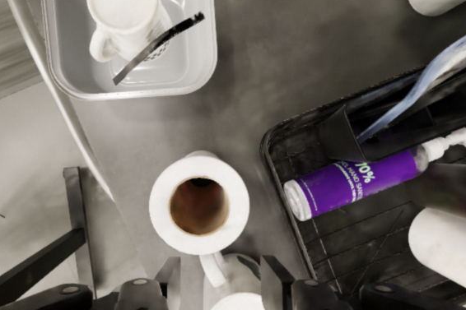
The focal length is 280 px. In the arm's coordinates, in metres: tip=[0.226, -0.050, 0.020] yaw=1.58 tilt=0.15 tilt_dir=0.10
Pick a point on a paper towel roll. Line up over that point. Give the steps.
Paper towel roll: at (211, 210)
Where the gripper would land: (216, 241)
Offset right in the picture ≈ -0.002 m
Offset up in the picture ≈ 0.007 m
Picture right, in the arm's axes = (cos(yaw), sin(yaw)) = (cos(1.58), sin(1.58)) = (-0.009, 1.000)
Picture up, in the arm's axes = (-sin(yaw), cos(yaw)) = (-1.000, -0.009)
Move = offset right × picture right + offset up × picture up = -0.002 × (-0.009, 1.000) + 0.007 × (-1.000, -0.009) = (-0.007, -0.002) m
Target = tip + move = (0.226, -0.050) + (-0.007, -0.002) = (0.219, -0.052) m
Length of the move = √((-0.007)² + (-0.002)²) = 0.007 m
Already lined up (within 0.02 m)? 0.007 < 0.02, so yes
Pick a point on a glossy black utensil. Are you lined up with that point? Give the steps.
Glossy black utensil: at (164, 35)
Where the gripper would land: (216, 241)
Offset right in the picture ≈ -0.053 m
Offset up in the picture ≈ 0.187 m
Picture right, in the arm's axes = (cos(yaw), sin(yaw)) = (cos(1.58), sin(1.58)) = (-0.009, 1.000)
Picture up, in the arm's axes = (-sin(yaw), cos(yaw)) = (-1.000, -0.009)
Move = offset right × picture right + offset up × picture up = -0.053 × (-0.009, 1.000) + 0.187 × (-1.000, -0.009) = (-0.187, -0.055) m
Target = tip + move = (0.226, -0.050) + (-0.187, -0.055) = (0.039, -0.105) m
Length of the move = √((-0.187)² + (-0.055)²) = 0.195 m
Lined up (within 0.02 m)? 0.195 ≥ 0.02, so no
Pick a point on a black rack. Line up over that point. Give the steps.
Black rack: at (290, 126)
Where the gripper would land: (216, 241)
Offset right in the picture ≈ 0.082 m
Offset up in the picture ≈ 0.083 m
Picture right, in the arm's axes = (cos(yaw), sin(yaw)) = (cos(1.58), sin(1.58)) = (-0.009, 1.000)
Picture up, in the arm's axes = (-sin(yaw), cos(yaw)) = (-1.000, -0.009)
Move = offset right × picture right + offset up × picture up = 0.082 × (-0.009, 1.000) + 0.083 × (-1.000, -0.009) = (-0.084, 0.081) m
Target = tip + move = (0.226, -0.050) + (-0.084, 0.081) = (0.142, 0.031) m
Length of the move = √((-0.084)² + 0.081²) = 0.117 m
Already lined up (within 0.02 m)? 0.117 ≥ 0.02, so no
